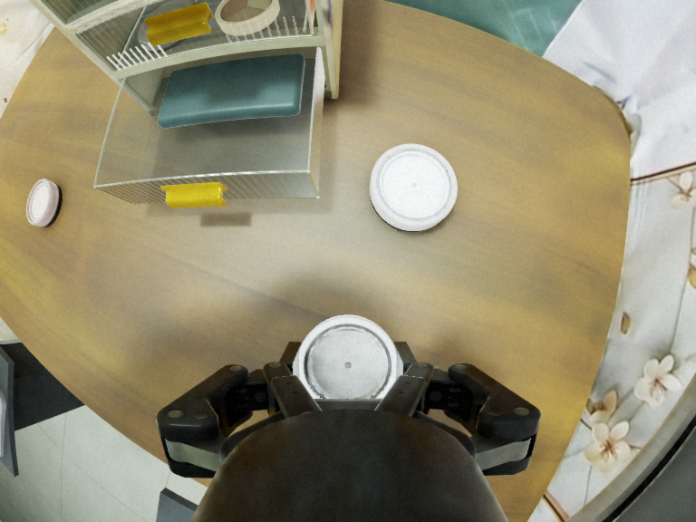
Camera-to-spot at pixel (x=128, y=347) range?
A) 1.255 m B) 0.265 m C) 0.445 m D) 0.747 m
B
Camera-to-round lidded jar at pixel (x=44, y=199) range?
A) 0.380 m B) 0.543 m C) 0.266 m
C
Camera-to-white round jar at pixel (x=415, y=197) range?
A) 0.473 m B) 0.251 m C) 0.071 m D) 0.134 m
B
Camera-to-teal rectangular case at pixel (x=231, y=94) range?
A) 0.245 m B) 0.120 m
A
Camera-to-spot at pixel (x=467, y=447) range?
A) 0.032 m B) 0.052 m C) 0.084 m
C
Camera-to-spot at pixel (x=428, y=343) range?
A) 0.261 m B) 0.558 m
A
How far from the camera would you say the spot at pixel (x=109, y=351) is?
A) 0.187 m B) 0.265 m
B
